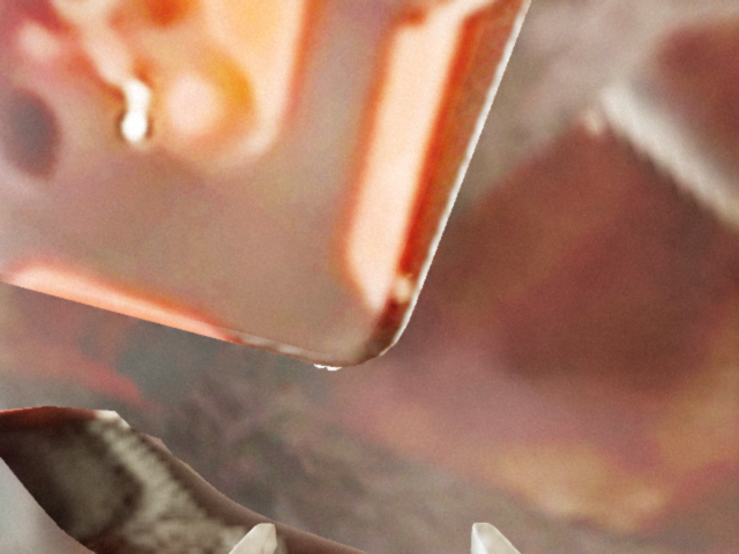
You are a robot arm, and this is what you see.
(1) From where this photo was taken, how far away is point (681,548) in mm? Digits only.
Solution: 148
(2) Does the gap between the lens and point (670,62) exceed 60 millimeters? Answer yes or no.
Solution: yes
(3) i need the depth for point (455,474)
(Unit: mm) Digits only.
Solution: 154
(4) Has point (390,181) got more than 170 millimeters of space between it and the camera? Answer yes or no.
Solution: no
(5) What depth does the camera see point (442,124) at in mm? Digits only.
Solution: 85
